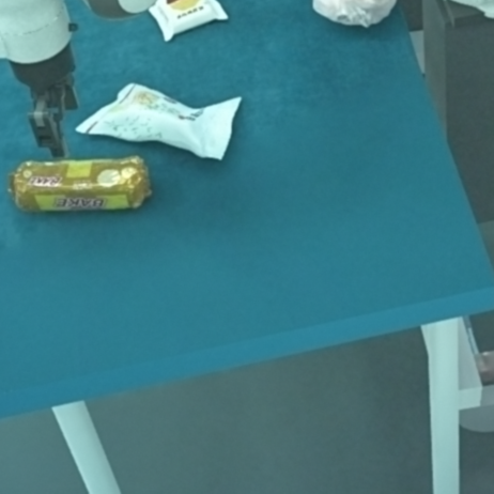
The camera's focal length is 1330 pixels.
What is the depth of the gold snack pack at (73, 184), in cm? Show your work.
True size ≈ 19.1 cm
Edges: (8, 188), (148, 181)
Size in pixels = sqrt((148 - 8)^2 + (188 - 181)^2) = 140 px
Distance from the camera = focal length * true size / size in pixels = 1330 * 19.1 / 140 = 181.5 cm
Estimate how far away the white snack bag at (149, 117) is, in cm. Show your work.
True size ≈ 18.6 cm
Edges: (98, 111), (230, 128)
Size in pixels = sqrt((230 - 98)^2 + (128 - 111)^2) = 133 px
Distance from the camera = focal length * true size / size in pixels = 1330 * 18.6 / 133 = 186.0 cm
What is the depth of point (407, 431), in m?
2.288
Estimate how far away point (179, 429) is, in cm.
232.8
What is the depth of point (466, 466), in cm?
223.4
